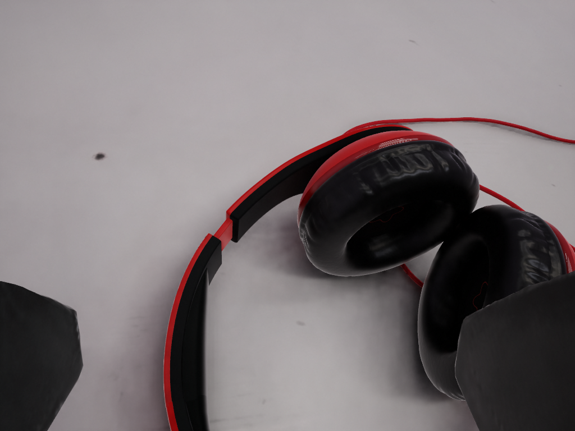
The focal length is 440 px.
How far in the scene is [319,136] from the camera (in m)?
0.315

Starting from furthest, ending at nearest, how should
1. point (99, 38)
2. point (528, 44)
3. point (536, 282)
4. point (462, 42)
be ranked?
point (528, 44), point (462, 42), point (99, 38), point (536, 282)

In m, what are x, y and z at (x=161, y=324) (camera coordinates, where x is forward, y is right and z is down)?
(0.212, -0.061, 0.052)

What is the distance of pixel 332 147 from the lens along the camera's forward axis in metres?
0.219

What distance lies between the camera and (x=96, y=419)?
0.601ft

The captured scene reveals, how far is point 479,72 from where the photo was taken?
41.8 centimetres

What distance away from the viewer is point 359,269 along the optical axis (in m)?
0.235

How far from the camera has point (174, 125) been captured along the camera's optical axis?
290 mm

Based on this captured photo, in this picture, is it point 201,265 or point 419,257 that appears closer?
point 201,265

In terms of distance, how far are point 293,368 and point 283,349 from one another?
1.0cm

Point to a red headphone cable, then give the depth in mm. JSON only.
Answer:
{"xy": [466, 118], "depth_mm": 363}

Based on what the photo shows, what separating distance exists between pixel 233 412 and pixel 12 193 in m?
0.162

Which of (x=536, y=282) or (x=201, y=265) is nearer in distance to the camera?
(x=536, y=282)

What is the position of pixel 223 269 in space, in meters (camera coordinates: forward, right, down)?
(0.237, -0.034, 0.029)

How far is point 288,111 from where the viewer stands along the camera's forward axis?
323mm

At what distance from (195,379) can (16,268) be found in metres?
0.113

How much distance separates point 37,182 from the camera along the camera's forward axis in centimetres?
24.2

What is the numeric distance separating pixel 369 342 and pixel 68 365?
18.2cm
